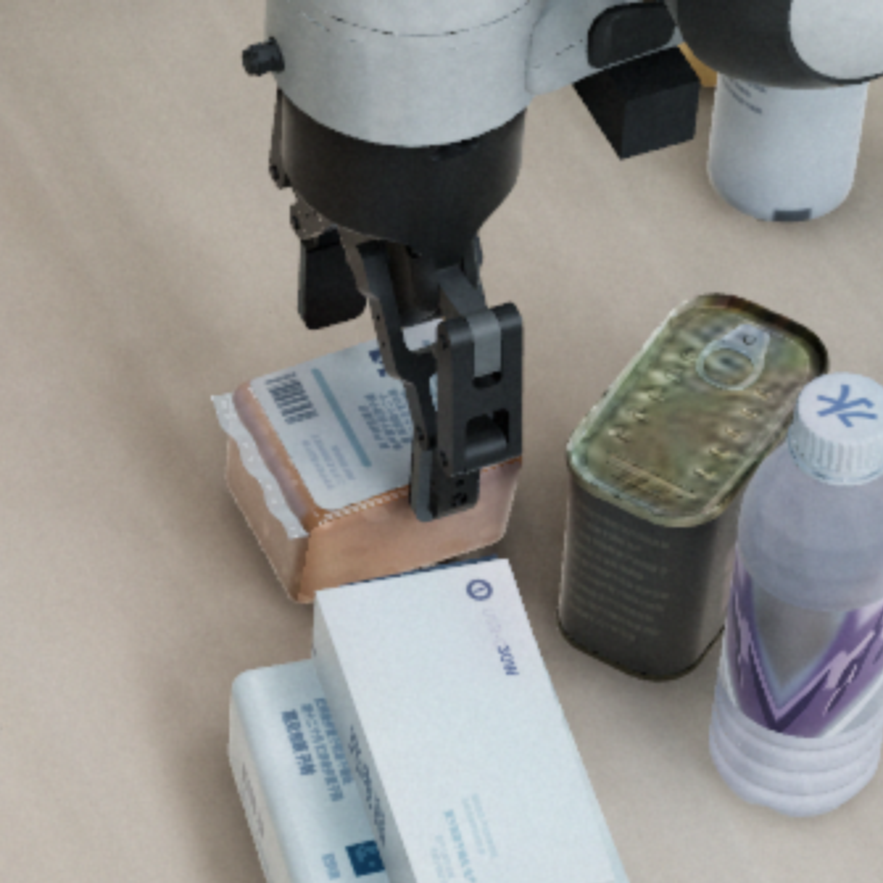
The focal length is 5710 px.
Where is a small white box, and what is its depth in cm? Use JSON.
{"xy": [449, 781], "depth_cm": 173.6}
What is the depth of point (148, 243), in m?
1.99
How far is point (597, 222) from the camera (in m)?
2.00
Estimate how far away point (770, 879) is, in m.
1.81
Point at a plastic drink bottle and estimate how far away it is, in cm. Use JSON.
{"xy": [839, 633], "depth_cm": 175.6}
